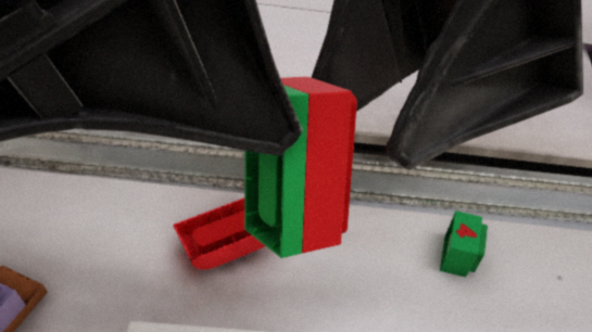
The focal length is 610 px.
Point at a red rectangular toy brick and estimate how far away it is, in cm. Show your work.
Position in the image: (219, 232)
Edges: (208, 211), (229, 261)
Apparent size = √((229 - 208)² + (261 - 211)²) = 54 px
Real size ≈ 3.7 cm
Depth = focal length · real size / apparent size = 610 · 3.7 / 54 = 41.8 cm
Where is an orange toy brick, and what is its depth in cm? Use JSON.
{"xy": [9, 277], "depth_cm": 38.0}
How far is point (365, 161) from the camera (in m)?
0.504
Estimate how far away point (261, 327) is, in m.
0.395
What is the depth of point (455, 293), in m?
0.424
